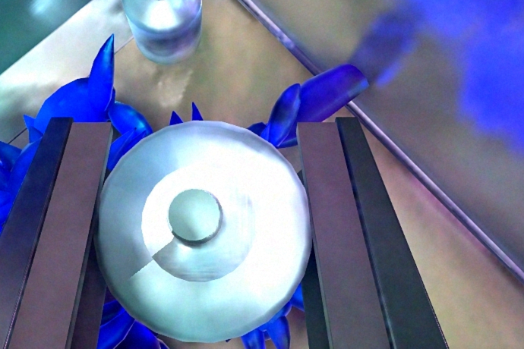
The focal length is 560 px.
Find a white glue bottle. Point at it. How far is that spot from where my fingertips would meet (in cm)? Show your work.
Where the fingertips would meet: at (205, 154), depth: about 11.4 cm
White glue bottle: at (165, 40), depth: about 26.4 cm
Ahead = object depth - fingertip depth = 26.4 - 11.4 = 15.0 cm
Right of the fingertips: about -2.1 cm
Down from the fingertips: about -4.8 cm
Distance = sqrt(ahead^2 + right^2 + down^2) = sqrt(15.0^2 + (-2.1)^2 + (-4.8)^2) = 15.9 cm
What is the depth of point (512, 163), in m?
0.201
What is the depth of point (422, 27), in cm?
19.1
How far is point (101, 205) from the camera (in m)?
0.092
